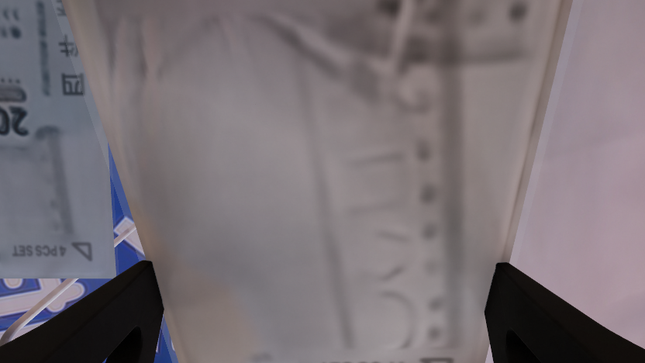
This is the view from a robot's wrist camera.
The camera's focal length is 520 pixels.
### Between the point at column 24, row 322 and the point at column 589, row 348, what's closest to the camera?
The point at column 589, row 348

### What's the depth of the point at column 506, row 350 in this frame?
105 mm

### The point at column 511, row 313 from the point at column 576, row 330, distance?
21 mm

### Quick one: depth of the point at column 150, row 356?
110 mm

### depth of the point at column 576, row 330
81 mm

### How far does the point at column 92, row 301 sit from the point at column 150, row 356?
26 mm

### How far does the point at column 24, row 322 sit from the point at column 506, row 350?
199 mm

